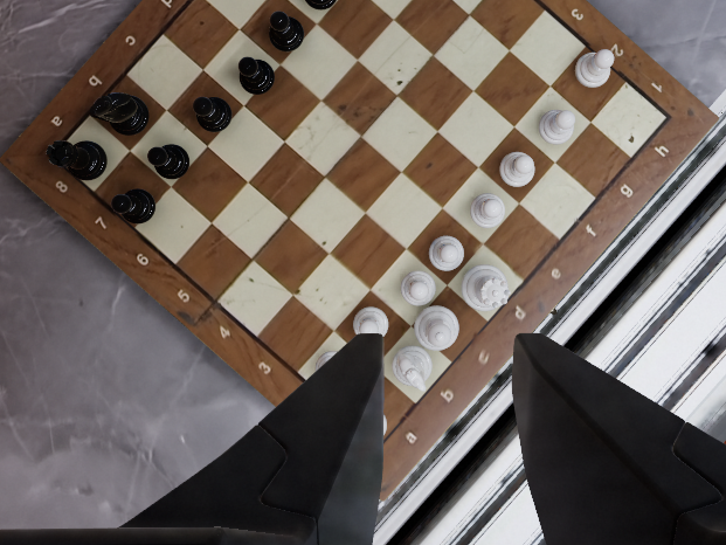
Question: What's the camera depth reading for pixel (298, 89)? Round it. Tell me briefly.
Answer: About 13 in.

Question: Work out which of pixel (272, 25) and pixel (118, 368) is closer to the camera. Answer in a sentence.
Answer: Pixel (272, 25) is nearer.

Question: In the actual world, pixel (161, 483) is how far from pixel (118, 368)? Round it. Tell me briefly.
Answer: Just about 2 in.

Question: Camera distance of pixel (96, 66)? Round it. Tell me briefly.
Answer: Maybe 13 in.

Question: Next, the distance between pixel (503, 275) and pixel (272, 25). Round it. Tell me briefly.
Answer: 6 in or so.

